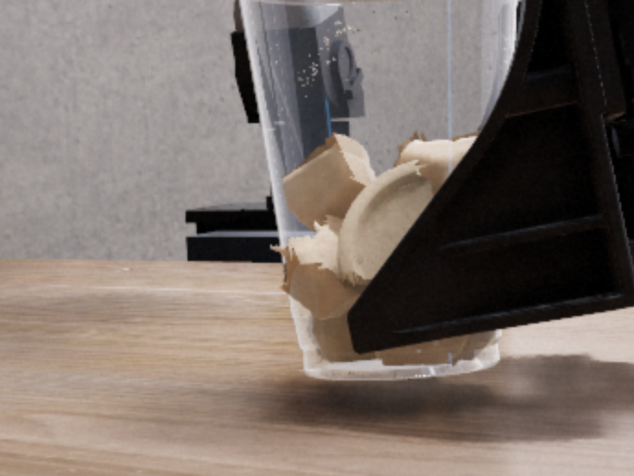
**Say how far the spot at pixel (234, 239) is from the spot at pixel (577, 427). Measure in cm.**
67.2 centimeters.

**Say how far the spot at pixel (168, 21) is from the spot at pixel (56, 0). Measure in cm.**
19.0 centimeters.

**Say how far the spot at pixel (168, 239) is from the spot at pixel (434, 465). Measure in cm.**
138.2 centimeters.

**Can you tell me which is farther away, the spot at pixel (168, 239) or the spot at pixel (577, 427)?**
The spot at pixel (168, 239).

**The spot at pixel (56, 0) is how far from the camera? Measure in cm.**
157.9 centimeters.

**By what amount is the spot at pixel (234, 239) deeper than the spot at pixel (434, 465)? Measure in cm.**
68.9 centimeters.

